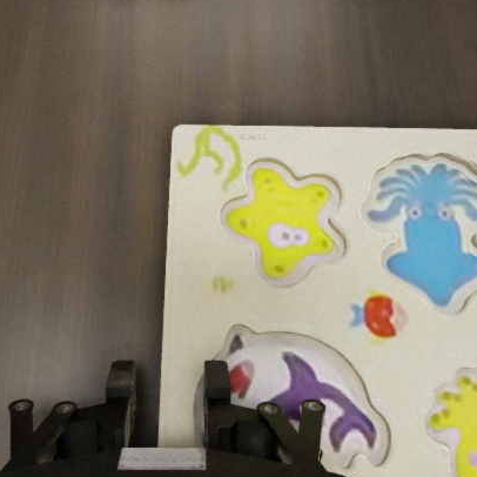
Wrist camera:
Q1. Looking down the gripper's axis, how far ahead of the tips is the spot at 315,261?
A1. 30mm.

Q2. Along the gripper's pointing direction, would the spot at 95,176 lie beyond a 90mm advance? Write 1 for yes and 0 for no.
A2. 0

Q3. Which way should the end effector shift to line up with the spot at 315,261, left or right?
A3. Right.

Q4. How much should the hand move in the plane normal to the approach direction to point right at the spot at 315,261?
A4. Right by 55mm / up by 35mm.

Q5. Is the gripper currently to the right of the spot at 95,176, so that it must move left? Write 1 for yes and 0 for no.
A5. 1

